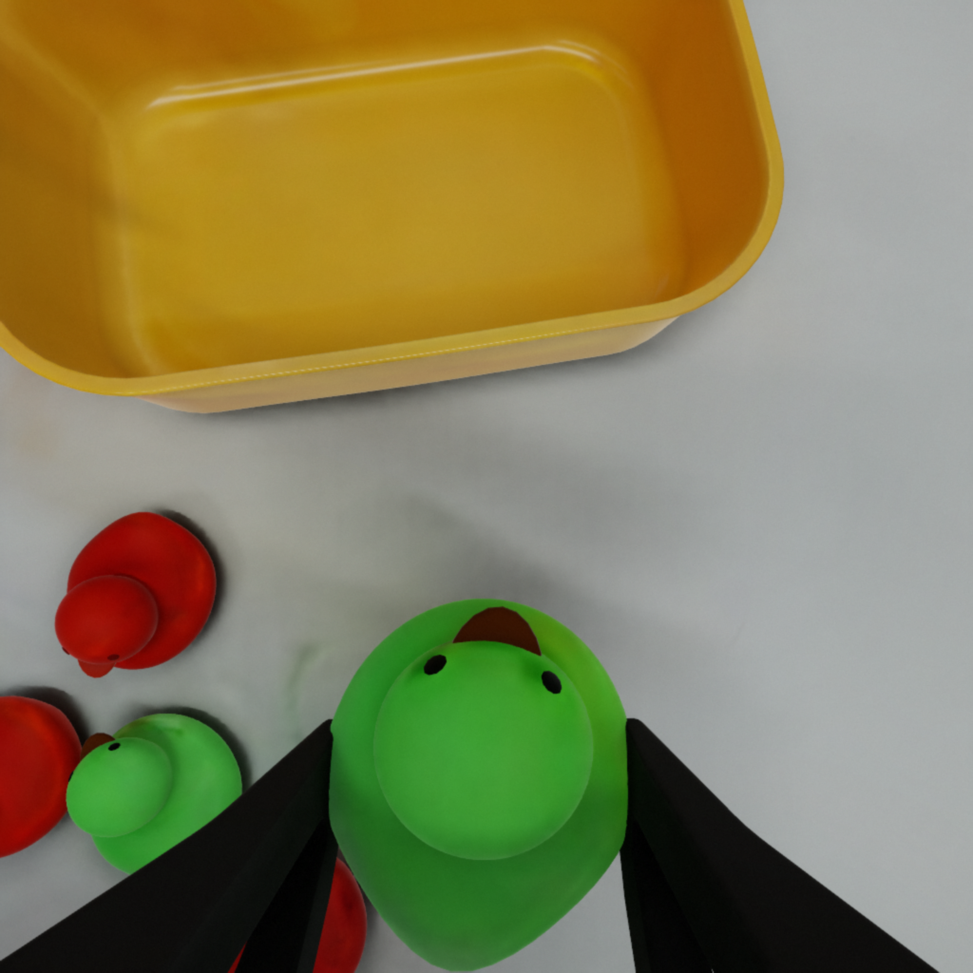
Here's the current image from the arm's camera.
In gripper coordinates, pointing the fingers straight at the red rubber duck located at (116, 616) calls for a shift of 111 mm left and 30 mm down.
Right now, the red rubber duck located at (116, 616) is 141 mm from the gripper tips.
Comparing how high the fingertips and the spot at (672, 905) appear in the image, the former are higher.
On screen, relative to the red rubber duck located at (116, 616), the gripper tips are lower.
